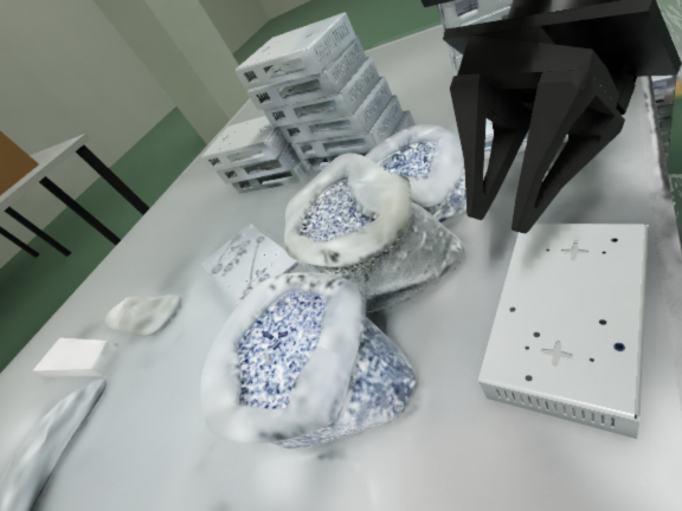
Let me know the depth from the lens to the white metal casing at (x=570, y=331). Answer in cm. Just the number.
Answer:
22.9
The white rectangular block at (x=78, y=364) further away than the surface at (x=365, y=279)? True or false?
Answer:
True
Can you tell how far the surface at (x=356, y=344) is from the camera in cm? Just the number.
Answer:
25.6
